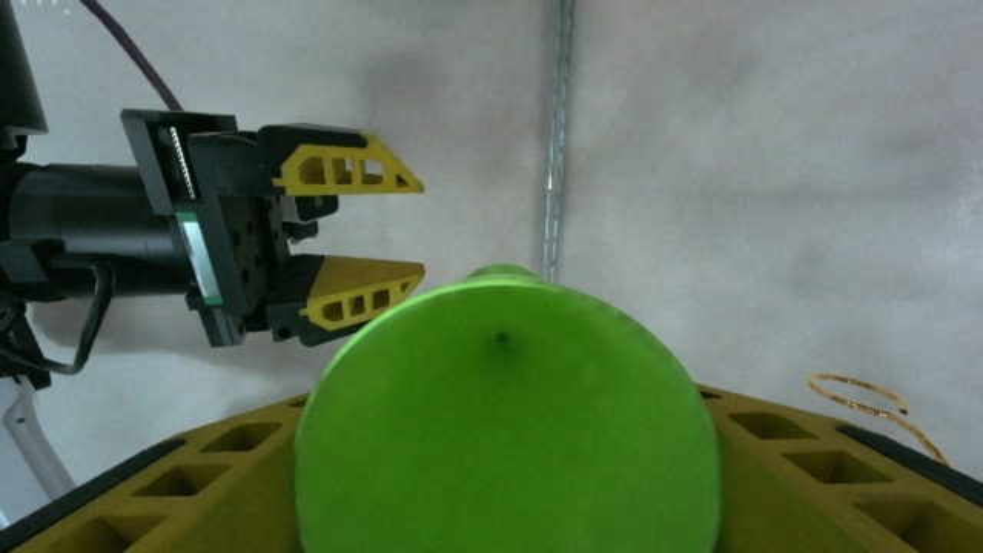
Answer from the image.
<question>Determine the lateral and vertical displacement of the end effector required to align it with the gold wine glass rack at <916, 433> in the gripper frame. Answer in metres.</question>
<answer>The in-plane displacement from the gripper axis to the gold wine glass rack at <916, 433> amounts to 0.249 m right and 0.100 m down.</answer>
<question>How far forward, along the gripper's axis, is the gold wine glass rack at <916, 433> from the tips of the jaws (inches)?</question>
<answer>Roughly 2.5 in.</answer>
